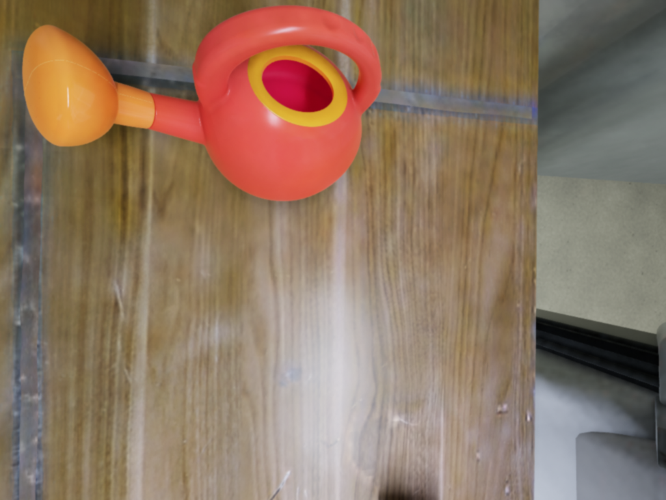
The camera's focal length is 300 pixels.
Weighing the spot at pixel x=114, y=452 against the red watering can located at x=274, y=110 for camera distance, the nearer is the red watering can located at x=274, y=110.
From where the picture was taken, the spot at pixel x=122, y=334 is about 0.26 m away.
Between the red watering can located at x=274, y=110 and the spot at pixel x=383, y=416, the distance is 0.29 m.
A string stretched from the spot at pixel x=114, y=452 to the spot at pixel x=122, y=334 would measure 0.10 m.
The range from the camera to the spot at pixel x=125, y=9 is 0.26 m.
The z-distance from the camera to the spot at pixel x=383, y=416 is 0.30 m.
